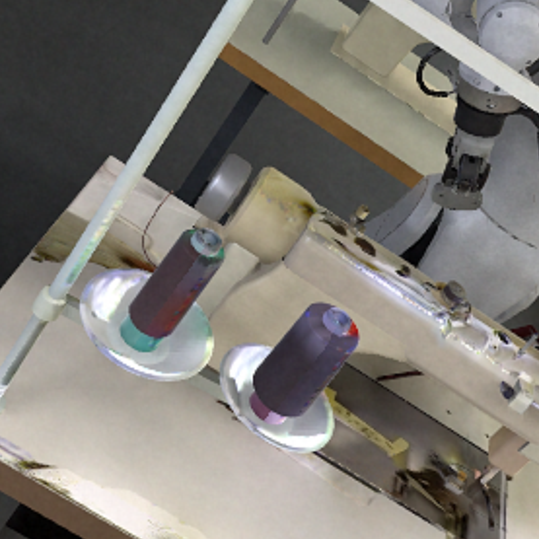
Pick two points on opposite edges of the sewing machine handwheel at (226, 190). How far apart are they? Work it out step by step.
Actual span ≈ 7.8 cm
Endpoints: (208, 218), (246, 161)
Span in pixels = √((246 − 208)² + (218 − 161)²) = 69 px
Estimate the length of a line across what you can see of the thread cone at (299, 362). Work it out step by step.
Actual span ≈ 5.9 cm
Endpoints: (276, 344), (327, 384)
Span in pixels = √((327 − 276)² + (384 − 344)²) = 65 px
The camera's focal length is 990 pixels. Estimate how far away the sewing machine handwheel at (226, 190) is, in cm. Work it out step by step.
Distance = focal length × actual span / span in pixels = 990 × 7.8 / 69 = 111.9 cm
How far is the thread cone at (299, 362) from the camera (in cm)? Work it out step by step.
Distance = focal length × actual span / span in pixels = 990 × 5.9 / 65 = 89.9 cm
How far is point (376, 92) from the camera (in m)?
2.06
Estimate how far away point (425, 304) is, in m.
1.12
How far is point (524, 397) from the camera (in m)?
1.13
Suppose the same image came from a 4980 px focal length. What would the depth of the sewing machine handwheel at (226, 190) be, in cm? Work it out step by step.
Distance = focal length × actual span / span in pixels = 4980 × 7.8 / 69 = 563.0 cm
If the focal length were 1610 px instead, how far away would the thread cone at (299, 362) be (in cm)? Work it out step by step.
Distance = focal length × actual span / span in pixels = 1610 × 5.9 / 65 = 146.1 cm
